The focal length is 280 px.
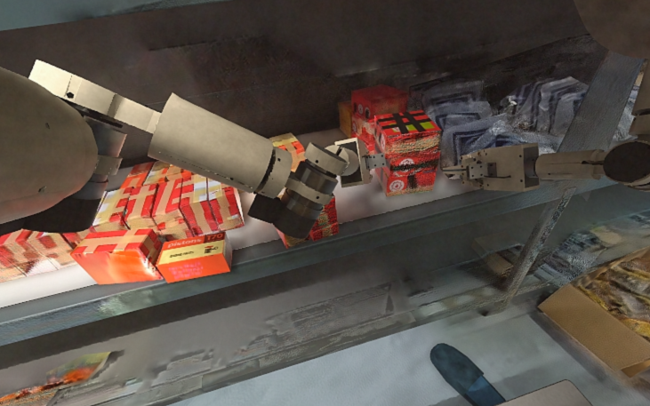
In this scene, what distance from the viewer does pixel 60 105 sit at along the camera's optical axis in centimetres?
18.2

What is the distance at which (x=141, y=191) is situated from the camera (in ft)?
2.10

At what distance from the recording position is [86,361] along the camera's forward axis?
2.706 feet

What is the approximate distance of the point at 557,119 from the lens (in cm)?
75.0

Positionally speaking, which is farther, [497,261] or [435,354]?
[497,261]

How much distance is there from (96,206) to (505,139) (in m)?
0.75

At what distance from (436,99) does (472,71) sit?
0.23m

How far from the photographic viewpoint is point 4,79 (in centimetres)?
14.0

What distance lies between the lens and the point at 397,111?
0.81 m

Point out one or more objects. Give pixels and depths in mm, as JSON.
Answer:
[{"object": "red box", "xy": [393, 130], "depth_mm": 621}]

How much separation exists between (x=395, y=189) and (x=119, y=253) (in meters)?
0.59

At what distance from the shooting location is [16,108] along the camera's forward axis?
13.5 cm

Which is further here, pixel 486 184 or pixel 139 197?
pixel 139 197

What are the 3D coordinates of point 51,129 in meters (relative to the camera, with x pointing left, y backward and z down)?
(0.157, -0.159, -0.042)

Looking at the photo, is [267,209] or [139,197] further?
[139,197]

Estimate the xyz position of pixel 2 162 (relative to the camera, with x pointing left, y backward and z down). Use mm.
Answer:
(144, -123, -18)

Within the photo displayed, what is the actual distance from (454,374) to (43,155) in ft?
3.49

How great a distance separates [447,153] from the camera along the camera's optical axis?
706 mm
